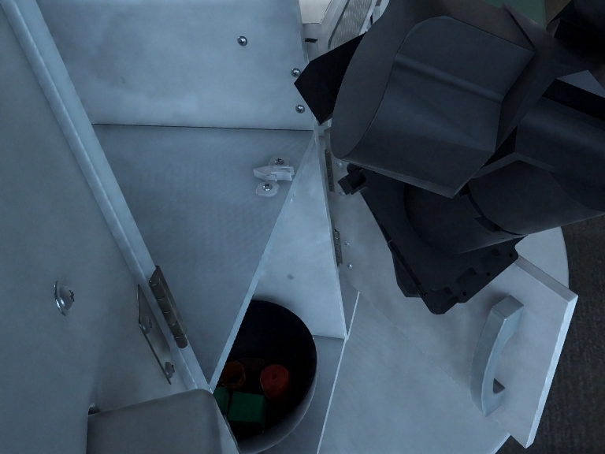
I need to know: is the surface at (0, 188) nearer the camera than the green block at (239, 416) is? yes
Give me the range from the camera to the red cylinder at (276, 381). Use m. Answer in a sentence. The distance between the lens and the red cylinder at (276, 381) is 0.601 metres.
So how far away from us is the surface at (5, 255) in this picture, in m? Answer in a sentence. Relative to the camera, the surface at (5, 255) sits at a depth of 0.127 metres.
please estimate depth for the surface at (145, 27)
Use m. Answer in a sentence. Relative to the camera, the surface at (145, 27) sits at a depth of 0.450 metres.
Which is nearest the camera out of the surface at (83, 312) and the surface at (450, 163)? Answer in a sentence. Comparing the surface at (83, 312) and the surface at (450, 163), the smaller distance from the camera belongs to the surface at (83, 312).
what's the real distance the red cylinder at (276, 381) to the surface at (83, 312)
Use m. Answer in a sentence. Between the red cylinder at (276, 381) and the surface at (83, 312), the distance is 0.453 metres.
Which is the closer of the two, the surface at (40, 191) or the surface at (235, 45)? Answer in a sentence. Checking the surface at (40, 191) against the surface at (235, 45), the one with less depth is the surface at (40, 191).
